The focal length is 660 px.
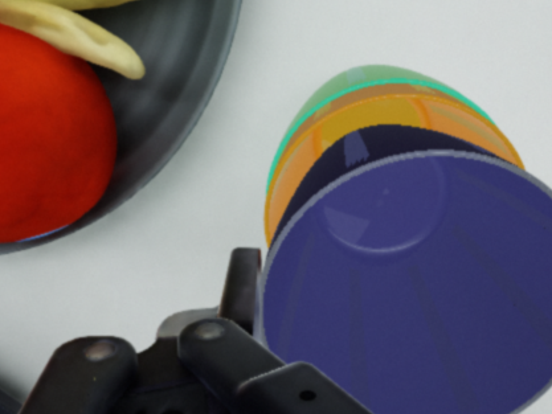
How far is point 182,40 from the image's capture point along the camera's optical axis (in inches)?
10.32

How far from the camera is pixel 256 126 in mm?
284

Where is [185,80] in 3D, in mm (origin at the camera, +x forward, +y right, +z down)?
(262, -35, -49)

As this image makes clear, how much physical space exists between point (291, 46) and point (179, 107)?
0.054m

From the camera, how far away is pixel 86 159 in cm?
22.9

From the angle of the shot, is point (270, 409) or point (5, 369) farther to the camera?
point (5, 369)

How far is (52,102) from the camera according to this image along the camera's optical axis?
21.5cm

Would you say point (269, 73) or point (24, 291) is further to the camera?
point (24, 291)

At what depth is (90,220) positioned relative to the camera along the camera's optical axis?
0.261 m

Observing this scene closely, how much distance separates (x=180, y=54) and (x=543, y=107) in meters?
0.152

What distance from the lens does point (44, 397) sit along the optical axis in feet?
0.329

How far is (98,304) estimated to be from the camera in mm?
320

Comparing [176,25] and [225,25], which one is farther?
[176,25]

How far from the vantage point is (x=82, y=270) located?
12.31 inches

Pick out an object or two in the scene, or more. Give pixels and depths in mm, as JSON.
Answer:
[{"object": "green cup", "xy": [369, 72], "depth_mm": 208}]

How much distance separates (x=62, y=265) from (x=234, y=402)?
0.757 feet

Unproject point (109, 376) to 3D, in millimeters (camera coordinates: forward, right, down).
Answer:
(105, -27, 27)

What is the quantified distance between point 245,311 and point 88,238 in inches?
7.64
